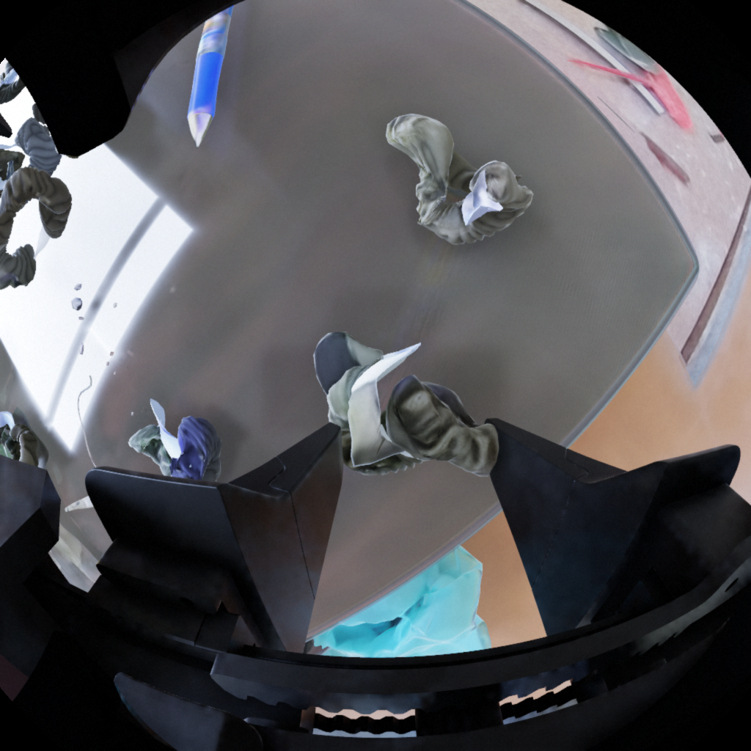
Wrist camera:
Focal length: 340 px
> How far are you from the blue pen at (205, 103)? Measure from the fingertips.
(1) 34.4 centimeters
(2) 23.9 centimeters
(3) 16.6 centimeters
3
